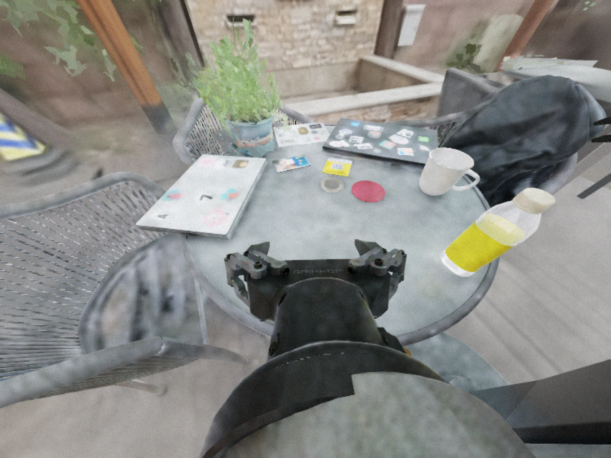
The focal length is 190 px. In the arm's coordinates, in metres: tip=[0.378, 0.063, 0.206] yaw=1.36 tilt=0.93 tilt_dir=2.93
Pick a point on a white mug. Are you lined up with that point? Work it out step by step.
White mug: at (444, 168)
Where the gripper would land, going straight down: (310, 285)
Error right in the picture ≈ 0.315 m
Error up in the picture ≈ 0.234 m
Picture right, in the arm's axes = (cos(yaw), sin(yaw)) = (cos(1.36), sin(1.36)) = (0.209, 0.978)
Picture up, in the arm's axes = (-sin(yaw), cos(yaw)) = (-0.978, 0.209)
Move = error right × picture right + error up × picture up = 0.315 × (0.209, 0.978) + 0.234 × (-0.978, 0.209) = (-0.163, 0.357) m
Target = tip + move = (0.378, 0.063) + (-0.163, 0.357) = (0.215, 0.420) m
Distance to move = √((-0.163)² + 0.357²) = 0.392 m
Lined up (within 0.02 m)? 0.392 ≥ 0.02, so no
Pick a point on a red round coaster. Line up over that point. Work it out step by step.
Red round coaster: at (378, 194)
Where the gripper would land, going straight down: (310, 285)
Error right in the picture ≈ 0.195 m
Error up in the picture ≈ 0.252 m
Picture right, in the arm's axes = (cos(yaw), sin(yaw)) = (cos(1.36), sin(1.36)) = (0.209, 0.978)
Picture up, in the arm's axes = (-sin(yaw), cos(yaw)) = (-0.978, 0.209)
Move = error right × picture right + error up × picture up = 0.195 × (0.209, 0.978) + 0.252 × (-0.978, 0.209) = (-0.206, 0.243) m
Target = tip + move = (0.378, 0.063) + (-0.206, 0.243) = (0.172, 0.306) m
Distance to move = √((-0.206)² + 0.243²) = 0.319 m
Lined up before the move (within 0.02 m)? 0.319 ≥ 0.02, so no
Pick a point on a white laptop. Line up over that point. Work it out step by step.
White laptop: at (227, 197)
Where the gripper would land, going straight down: (310, 285)
Error right in the picture ≈ -0.206 m
Error up in the picture ≈ 0.232 m
Picture right, in the arm's axes = (cos(yaw), sin(yaw)) = (cos(1.36), sin(1.36)) = (0.209, 0.978)
Picture up, in the arm's axes = (-sin(yaw), cos(yaw)) = (-0.978, 0.209)
Move = error right × picture right + error up × picture up = -0.206 × (0.209, 0.978) + 0.232 × (-0.978, 0.209) = (-0.270, -0.153) m
Target = tip + move = (0.378, 0.063) + (-0.270, -0.153) = (0.108, -0.090) m
Distance to move = √((-0.270)² + (-0.153)²) = 0.310 m
Lined up before the move (within 0.02 m)? 0.310 ≥ 0.02, so no
